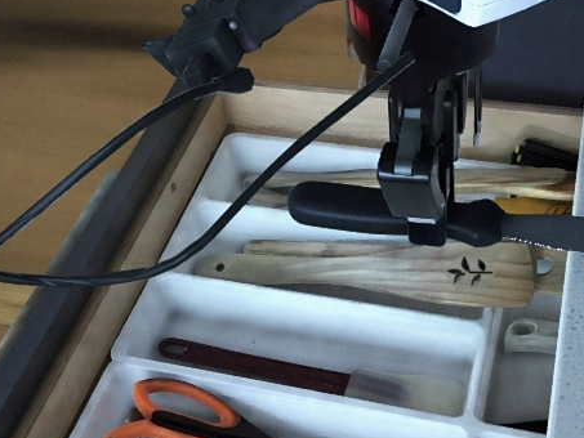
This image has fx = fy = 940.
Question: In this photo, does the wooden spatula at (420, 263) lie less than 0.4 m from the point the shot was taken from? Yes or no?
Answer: no

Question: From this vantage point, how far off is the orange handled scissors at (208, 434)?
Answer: approx. 0.665 m

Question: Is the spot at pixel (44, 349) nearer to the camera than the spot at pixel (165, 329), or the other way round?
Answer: the spot at pixel (44, 349)

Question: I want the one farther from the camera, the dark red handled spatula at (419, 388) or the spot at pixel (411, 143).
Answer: the dark red handled spatula at (419, 388)

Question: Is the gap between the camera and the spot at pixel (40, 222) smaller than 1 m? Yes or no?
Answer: no

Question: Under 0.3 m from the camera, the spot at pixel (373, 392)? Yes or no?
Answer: no

